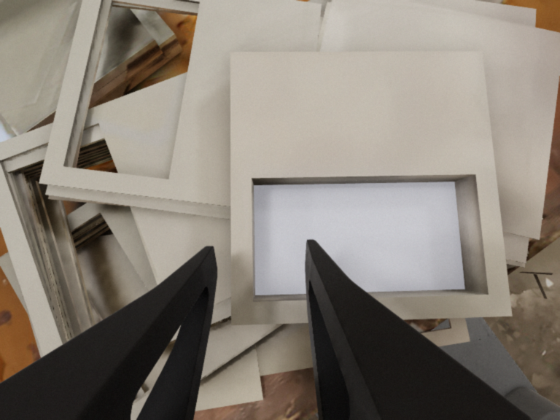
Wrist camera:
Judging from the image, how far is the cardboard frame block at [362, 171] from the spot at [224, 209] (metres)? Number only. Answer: 0.068
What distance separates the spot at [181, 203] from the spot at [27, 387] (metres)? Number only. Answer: 0.106
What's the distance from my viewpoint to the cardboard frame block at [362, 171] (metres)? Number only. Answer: 0.130
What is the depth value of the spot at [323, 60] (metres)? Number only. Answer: 0.136
